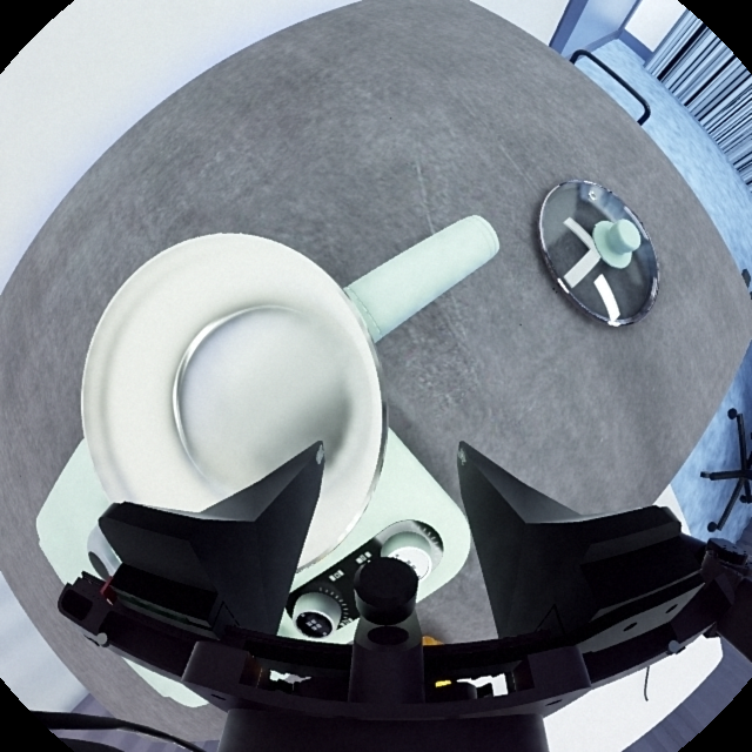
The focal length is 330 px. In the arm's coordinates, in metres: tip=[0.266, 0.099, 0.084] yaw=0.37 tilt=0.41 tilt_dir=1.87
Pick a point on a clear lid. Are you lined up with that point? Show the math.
Clear lid: pixel (576, 243)
Spot straight below the gripper: (387, 429)
Gap right in the picture ≈ 0.175 m
Gap up in the picture ≈ 0.155 m
Picture right, in the arm's axes = (cos(yaw), sin(yaw)) = (cos(0.37), sin(0.37)) = (0.932, 0.362)
Picture up, in the arm's axes = (-sin(yaw), cos(yaw)) = (-0.362, 0.932)
Move = gap right · picture right + gap up · picture up = 0.175 · (0.932, 0.362) + 0.155 · (-0.362, 0.932) = (0.107, 0.208) m
Goal = tip + move = (0.266, 0.099) + (0.107, 0.208) = (0.373, 0.307) m
Length of the move = √(0.107² + 0.208²) = 0.234 m
Lined up (within 0.02 m)? 0.234 ≥ 0.02, so no
